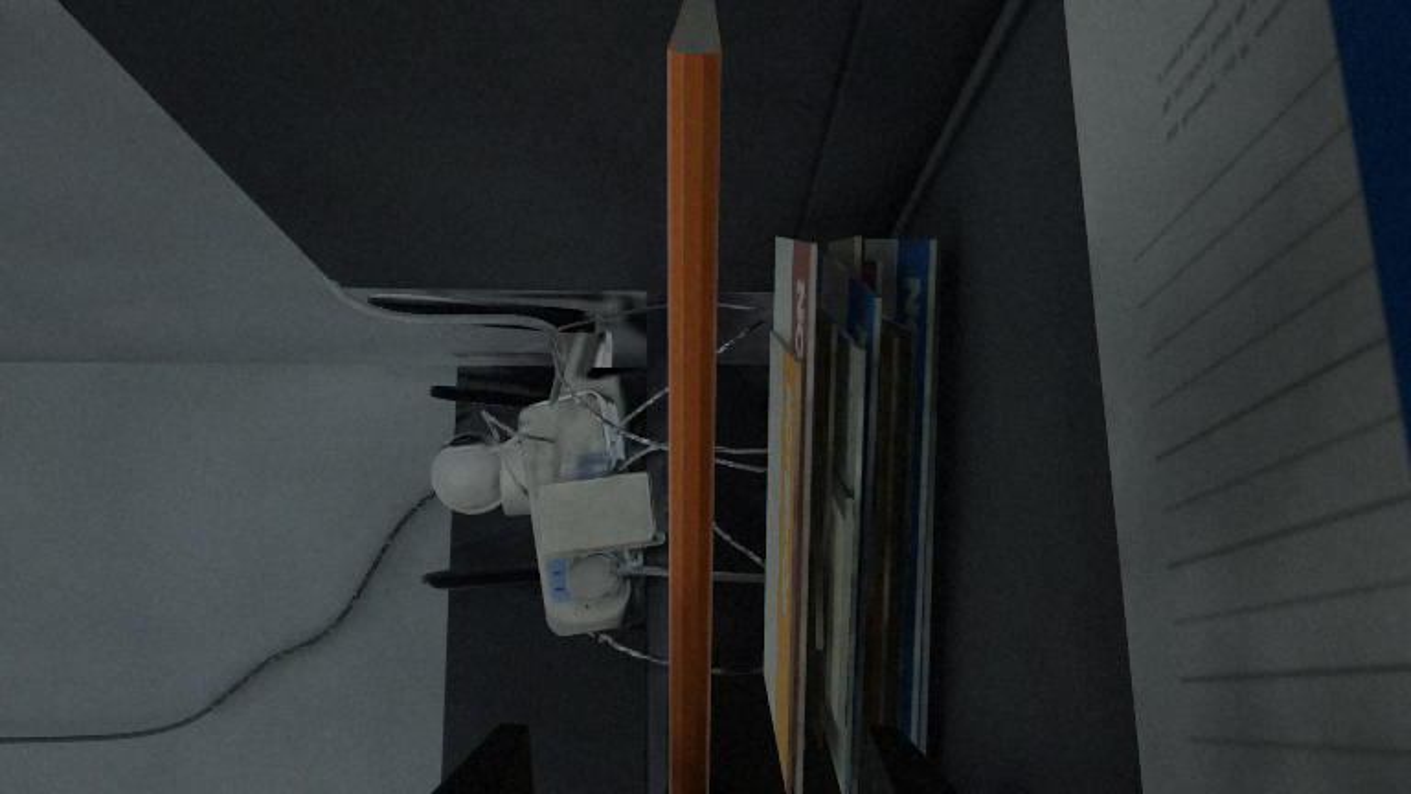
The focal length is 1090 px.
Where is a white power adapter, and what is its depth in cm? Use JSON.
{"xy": [620, 508], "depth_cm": 76.5}
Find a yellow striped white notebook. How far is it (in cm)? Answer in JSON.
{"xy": [781, 458], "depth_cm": 52.8}
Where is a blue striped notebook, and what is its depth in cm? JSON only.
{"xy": [915, 306], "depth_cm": 49.0}
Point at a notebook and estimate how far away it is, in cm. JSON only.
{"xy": [890, 397], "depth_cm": 47.4}
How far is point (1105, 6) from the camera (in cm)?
25.4
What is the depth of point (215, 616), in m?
1.128
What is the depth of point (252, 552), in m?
1.142
